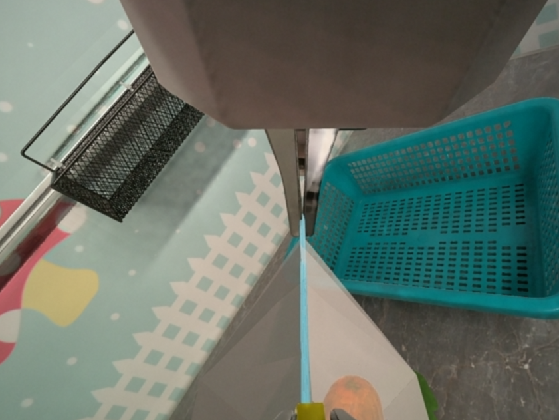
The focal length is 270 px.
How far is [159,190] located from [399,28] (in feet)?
1.958

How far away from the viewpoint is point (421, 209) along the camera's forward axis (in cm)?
43.7

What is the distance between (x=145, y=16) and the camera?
22mm

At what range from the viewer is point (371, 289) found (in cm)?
30.3

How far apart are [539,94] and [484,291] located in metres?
0.353

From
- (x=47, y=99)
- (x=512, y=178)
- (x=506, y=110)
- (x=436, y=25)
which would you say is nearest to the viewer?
(x=436, y=25)

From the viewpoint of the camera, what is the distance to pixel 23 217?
44.1cm

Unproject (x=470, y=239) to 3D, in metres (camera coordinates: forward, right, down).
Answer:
(0.353, 0.268, 0.043)

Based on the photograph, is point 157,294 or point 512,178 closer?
point 512,178

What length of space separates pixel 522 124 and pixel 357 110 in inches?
16.84

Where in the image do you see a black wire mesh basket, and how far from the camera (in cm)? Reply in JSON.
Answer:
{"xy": [98, 200], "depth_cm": 43.3}

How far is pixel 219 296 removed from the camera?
65.3 cm

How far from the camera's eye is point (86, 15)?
47.4cm

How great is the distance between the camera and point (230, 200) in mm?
637

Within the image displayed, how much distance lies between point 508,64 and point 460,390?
0.582m

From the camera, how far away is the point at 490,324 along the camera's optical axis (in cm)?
29.0

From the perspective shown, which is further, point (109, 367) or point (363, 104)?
point (109, 367)

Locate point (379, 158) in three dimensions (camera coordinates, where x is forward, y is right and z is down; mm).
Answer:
(597, 230, -116)
